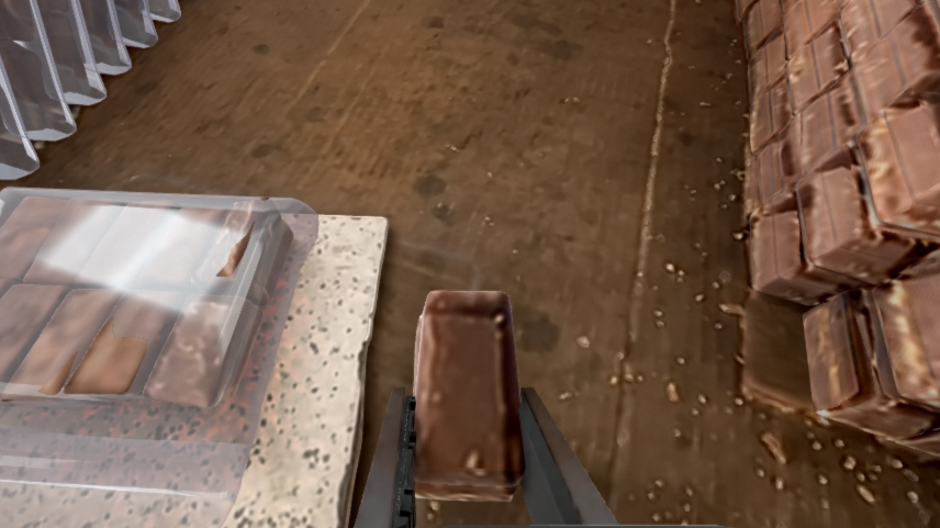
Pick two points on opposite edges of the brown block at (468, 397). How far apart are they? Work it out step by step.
Real span ≈ 6.1 cm
Opposite edges: (467, 290), (470, 500)
Span in the image = √((470 − 467)² + (500 − 290)²) = 210 px
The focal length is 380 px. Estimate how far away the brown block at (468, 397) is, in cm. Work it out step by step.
Distance = focal length × real span / span in the image = 380 × 6.1 / 210 = 11.0 cm
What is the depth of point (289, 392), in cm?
18.3
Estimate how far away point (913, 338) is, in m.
0.15
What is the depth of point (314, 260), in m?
0.22
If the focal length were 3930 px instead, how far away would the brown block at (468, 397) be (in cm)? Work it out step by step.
Distance = focal length × real span / span in the image = 3930 × 6.1 / 210 = 114.2 cm
